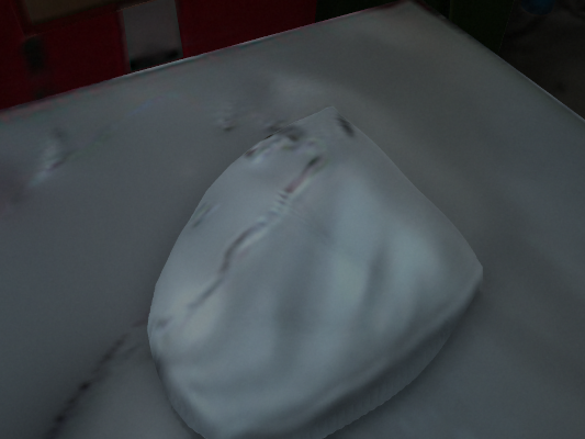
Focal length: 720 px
Pixel (288, 260) closer than 10 inches to the lens?
A) No B) Yes

B

What's the distance between pixel (177, 348) and pixel (361, 328)?
A) 2 inches B) 9 inches C) 4 inches

A

Could you estimate how far pixel (314, 250) is from the camera?
A) 5 inches B) 2 inches C) 9 inches

C

Check whether the distance from the camera to pixel (382, 401) is below 4 inches.
A) Yes B) No

B

Report the depth value at pixel (321, 375).
A) 8 inches B) 3 inches C) 12 inches D) 5 inches

A

I need to know if pixel (290, 261) is closer than 15 inches to the camera.
A) No B) Yes

B

From where this photo was taken, how far away is pixel (361, 328)?
A) 4 inches B) 8 inches C) 15 inches

B

Tell me the distance from the viewpoint to pixel (177, 348).
A) 8 inches B) 14 inches

A

